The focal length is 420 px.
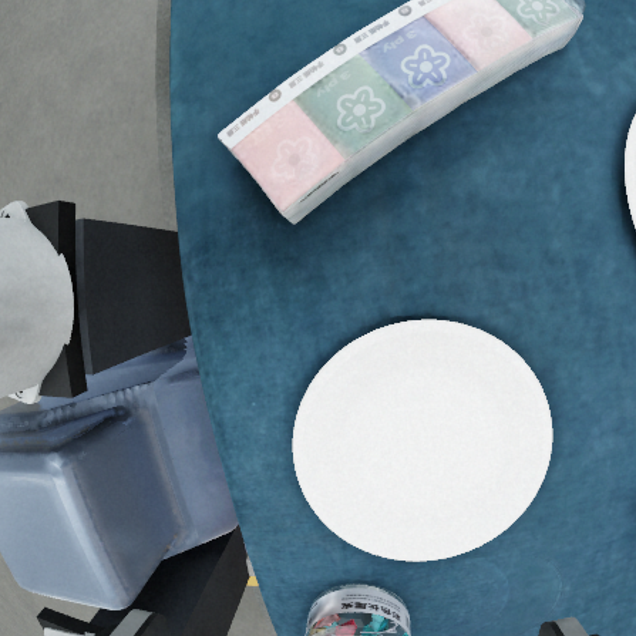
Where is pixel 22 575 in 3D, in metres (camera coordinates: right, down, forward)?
(-0.386, 0.306, 0.373)

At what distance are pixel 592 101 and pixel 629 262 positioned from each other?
13.8cm

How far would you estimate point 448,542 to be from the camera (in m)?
0.308

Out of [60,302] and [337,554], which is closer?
[60,302]

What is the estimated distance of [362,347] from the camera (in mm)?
296

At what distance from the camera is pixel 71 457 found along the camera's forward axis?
0.361 metres

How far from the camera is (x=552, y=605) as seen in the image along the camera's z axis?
315 millimetres

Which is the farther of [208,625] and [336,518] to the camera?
[208,625]

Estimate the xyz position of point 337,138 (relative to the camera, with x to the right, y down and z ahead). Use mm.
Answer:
(10, -114, 253)

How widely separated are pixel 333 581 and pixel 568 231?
367mm

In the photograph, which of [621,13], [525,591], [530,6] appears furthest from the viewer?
[525,591]

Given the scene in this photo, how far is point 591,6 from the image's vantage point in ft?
0.817

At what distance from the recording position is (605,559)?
0.302 metres

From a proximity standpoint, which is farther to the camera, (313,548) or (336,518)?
(313,548)

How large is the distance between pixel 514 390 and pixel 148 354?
0.615 metres

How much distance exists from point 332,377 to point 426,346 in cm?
7.1

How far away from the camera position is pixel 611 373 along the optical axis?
286 mm

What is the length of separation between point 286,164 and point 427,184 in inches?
4.11

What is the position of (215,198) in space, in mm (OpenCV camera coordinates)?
(-80, -93, 315)

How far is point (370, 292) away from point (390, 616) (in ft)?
0.912

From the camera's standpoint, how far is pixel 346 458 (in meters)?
0.322

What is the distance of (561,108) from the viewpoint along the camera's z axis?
0.268 m

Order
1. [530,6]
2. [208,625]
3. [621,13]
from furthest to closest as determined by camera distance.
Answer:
[208,625] > [621,13] > [530,6]
